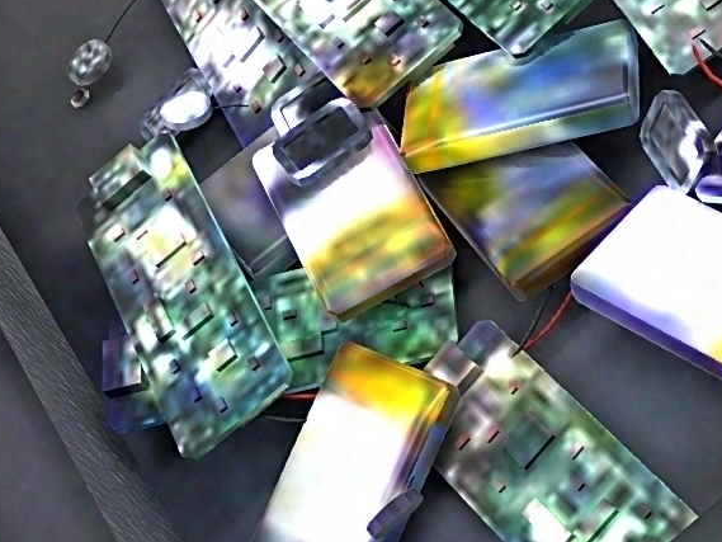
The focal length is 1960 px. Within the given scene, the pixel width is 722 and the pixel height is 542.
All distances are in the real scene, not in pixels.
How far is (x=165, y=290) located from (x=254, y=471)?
0.091 feet

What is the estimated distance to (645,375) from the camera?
24.2cm

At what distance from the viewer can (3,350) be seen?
0.874 feet

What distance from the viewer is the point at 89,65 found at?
311 mm

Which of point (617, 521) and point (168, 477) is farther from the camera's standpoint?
point (168, 477)

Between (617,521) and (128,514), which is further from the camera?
(128,514)

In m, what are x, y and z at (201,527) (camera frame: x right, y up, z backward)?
(-0.022, -0.035, -0.265)

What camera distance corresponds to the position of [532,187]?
0.826ft

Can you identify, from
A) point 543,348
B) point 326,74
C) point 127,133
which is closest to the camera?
point 543,348

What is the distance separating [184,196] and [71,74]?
0.047m

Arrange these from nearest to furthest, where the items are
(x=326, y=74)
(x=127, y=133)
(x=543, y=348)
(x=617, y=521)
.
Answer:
(x=617, y=521)
(x=543, y=348)
(x=326, y=74)
(x=127, y=133)

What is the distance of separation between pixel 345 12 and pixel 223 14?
0.104ft

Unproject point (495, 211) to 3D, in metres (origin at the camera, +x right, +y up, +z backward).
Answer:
(0.017, 0.008, -0.252)

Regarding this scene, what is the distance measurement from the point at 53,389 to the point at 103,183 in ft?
0.105

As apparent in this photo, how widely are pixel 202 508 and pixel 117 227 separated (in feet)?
0.140

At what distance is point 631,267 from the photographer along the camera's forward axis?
23.4 cm

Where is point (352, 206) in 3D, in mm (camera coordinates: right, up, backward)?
(-1, 9, -262)

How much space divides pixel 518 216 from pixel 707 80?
0.033 meters

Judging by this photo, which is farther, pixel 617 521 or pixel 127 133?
pixel 127 133

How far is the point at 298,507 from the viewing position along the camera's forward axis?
0.248m

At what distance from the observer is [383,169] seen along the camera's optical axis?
263 mm

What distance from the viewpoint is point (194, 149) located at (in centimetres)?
30.0

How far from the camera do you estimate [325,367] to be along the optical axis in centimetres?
26.0
